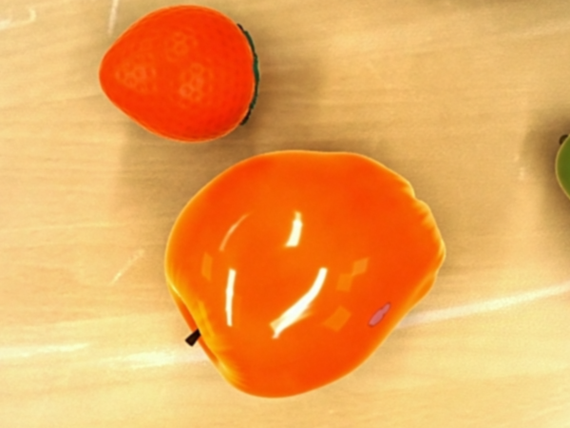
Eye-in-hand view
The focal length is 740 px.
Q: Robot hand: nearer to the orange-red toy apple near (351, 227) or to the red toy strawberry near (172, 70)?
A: the orange-red toy apple
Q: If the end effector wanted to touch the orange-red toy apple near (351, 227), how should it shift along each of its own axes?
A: right by 1.0 cm, down by 2.0 cm, forward by 10.5 cm
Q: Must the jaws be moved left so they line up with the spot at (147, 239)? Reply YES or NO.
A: YES
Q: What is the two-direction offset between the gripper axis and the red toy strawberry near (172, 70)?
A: left by 4.5 cm, up by 2.3 cm
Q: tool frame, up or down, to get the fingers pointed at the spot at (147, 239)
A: down
